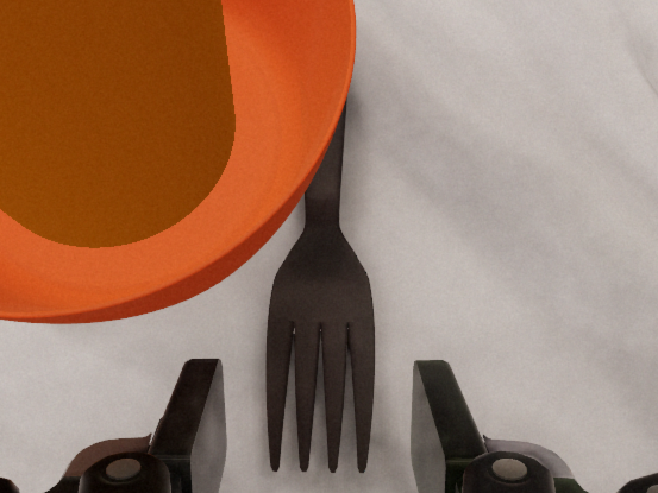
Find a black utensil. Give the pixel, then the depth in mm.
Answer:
(325, 288), 184 mm

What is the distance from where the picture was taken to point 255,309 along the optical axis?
0.606ft

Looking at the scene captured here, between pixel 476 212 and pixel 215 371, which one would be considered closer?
pixel 215 371

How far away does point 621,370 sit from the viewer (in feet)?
0.565

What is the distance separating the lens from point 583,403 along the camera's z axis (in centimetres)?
17.3

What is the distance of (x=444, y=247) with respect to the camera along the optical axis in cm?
19.0

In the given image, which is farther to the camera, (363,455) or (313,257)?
(313,257)

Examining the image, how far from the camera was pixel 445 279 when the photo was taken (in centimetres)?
18.7

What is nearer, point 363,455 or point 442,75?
point 363,455

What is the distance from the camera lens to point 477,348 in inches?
7.14

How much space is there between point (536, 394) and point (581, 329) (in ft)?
0.061

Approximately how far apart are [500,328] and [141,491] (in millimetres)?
109

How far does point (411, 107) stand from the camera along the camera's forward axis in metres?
0.190

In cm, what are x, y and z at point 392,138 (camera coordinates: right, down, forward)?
(1.6, -2.8, 19.6)

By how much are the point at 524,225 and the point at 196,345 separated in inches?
3.26

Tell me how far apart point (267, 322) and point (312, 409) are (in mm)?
26

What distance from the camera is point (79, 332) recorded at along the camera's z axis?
18.3 centimetres

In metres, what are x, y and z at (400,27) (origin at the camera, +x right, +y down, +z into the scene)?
(0.018, -0.057, 0.197)
